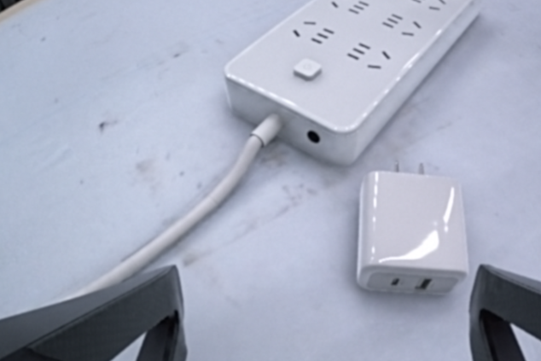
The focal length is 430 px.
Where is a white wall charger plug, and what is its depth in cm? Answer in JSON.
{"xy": [413, 206], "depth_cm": 18.2}
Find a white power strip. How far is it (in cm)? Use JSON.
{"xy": [312, 67], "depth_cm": 21.6}
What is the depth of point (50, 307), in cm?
6.0
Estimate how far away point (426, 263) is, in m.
0.17
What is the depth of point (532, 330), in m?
0.07
